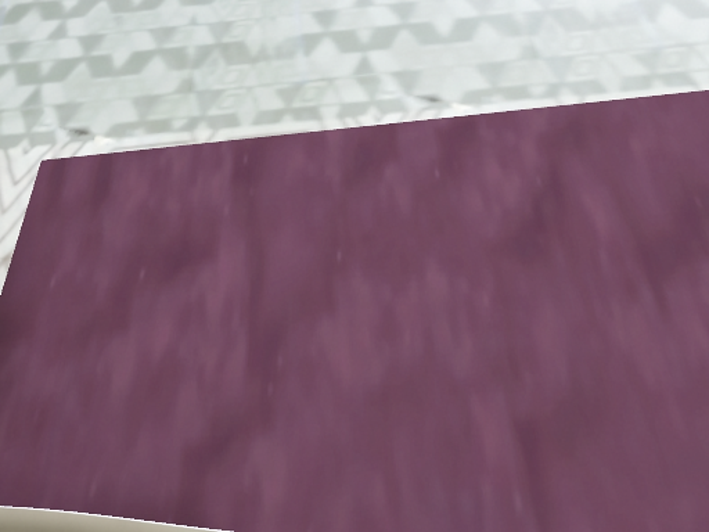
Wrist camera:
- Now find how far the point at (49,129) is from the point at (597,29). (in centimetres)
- roughly 25.2 cm
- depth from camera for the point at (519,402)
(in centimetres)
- roughly 24.5 cm
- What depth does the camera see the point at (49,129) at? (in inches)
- roughly 13.9 in
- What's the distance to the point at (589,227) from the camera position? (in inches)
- roughly 11.2 in
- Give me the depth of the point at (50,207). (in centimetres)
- roughly 32.3 cm
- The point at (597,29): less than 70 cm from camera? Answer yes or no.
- yes
